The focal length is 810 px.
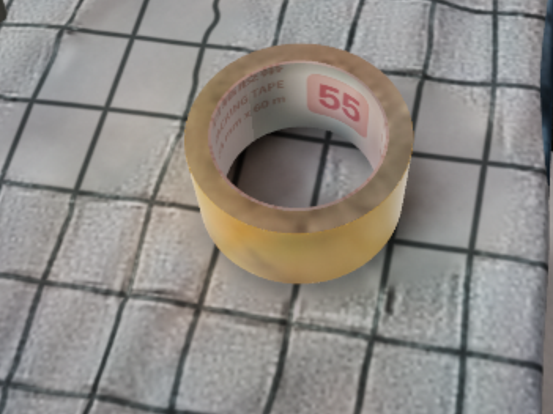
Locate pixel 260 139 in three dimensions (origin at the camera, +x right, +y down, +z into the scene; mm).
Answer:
(-8, -33, 393)

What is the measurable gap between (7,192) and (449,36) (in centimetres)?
23.4

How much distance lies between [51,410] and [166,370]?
0.05 metres

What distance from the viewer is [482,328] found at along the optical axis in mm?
341

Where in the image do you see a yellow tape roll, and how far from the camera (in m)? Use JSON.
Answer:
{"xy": [254, 229], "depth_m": 0.314}

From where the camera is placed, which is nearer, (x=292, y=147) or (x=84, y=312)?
(x=84, y=312)

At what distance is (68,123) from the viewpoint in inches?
15.86

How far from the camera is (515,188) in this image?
37.3cm

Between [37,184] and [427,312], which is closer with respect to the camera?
[427,312]

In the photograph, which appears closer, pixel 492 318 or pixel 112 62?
pixel 492 318

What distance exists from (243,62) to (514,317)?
16.0 centimetres

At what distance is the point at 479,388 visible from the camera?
0.33 meters

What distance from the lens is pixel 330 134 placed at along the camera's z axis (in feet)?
1.29

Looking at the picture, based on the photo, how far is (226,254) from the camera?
0.36m

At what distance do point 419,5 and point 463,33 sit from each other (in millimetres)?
28

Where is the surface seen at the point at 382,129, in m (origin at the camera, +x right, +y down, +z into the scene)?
(0.045, -0.033, 0.342)

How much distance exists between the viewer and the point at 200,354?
0.34 meters

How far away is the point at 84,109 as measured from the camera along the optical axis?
1.334ft
